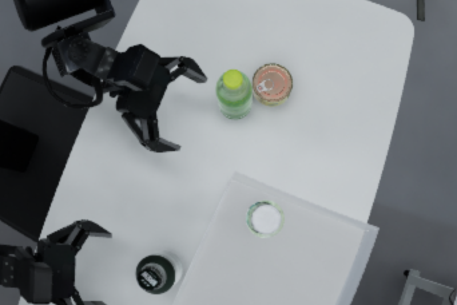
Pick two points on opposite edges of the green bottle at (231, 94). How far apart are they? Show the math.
Real size ≈ 5.7 cm
Edge pixels: (216, 94), (252, 94)
Size in pixels = 252 - 216 = 36 px
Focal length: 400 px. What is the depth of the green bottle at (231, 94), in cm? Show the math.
Depth = focal length * real size / size in pixels = 400 * 5.7 / 36 = 63.3 cm
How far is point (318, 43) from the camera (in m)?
0.780
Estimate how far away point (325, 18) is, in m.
0.795
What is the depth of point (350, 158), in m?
0.720
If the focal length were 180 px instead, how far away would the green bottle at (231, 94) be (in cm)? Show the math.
Depth = focal length * real size / size in pixels = 180 * 5.7 / 36 = 28.5 cm
